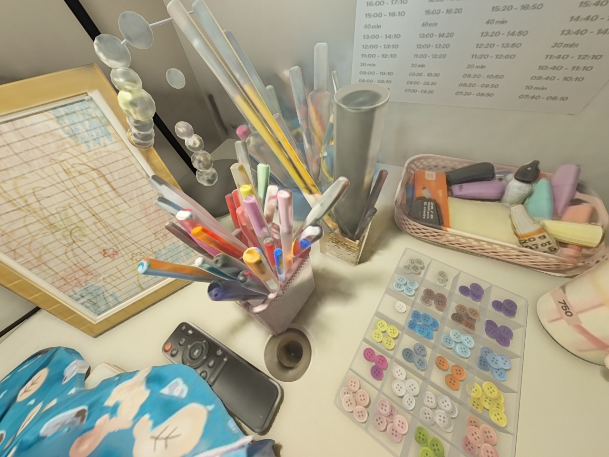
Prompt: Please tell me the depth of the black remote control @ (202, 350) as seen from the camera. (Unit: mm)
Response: About 225 mm from the camera.

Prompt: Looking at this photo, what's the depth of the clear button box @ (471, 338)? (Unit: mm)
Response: It's 205 mm away.

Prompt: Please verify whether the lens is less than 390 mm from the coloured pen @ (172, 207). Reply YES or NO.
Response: YES

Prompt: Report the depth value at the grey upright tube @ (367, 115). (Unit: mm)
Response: Roughly 141 mm.

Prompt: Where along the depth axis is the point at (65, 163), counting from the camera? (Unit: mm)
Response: Maybe 187 mm.

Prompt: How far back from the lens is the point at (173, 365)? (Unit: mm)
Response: About 212 mm from the camera.

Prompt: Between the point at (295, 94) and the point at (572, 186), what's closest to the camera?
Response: The closer one is the point at (295, 94).

